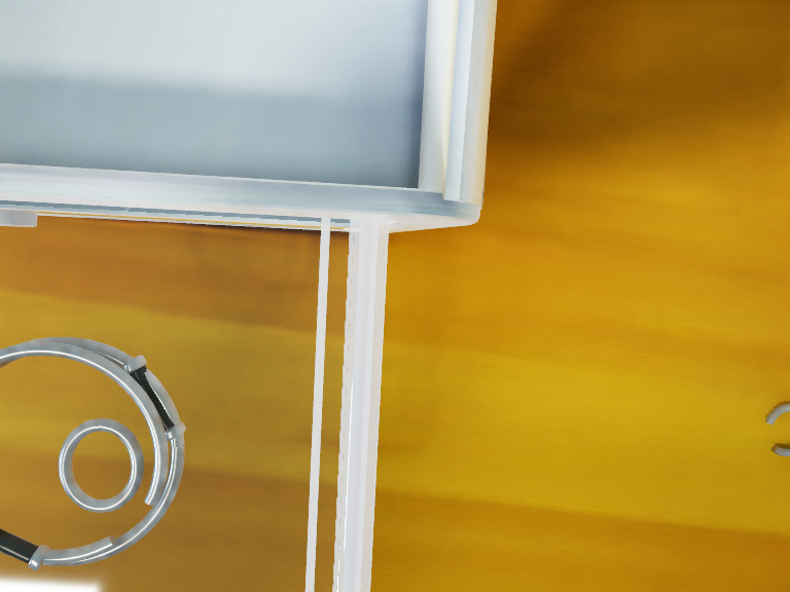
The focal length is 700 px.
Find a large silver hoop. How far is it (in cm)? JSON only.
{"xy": [145, 524], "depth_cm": 15.3}
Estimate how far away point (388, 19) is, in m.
0.094
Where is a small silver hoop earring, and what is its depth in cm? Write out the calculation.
Pixel: (134, 451)
Edge pixels: (100, 418), (100, 512)
Size in pixels = 512 - 418 = 94 px
Real size ≈ 2.1 cm
Depth = focal length * real size / size in pixels = 700 * 2.1 / 94 = 15.6 cm
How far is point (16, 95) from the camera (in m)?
0.090
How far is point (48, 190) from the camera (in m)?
0.070
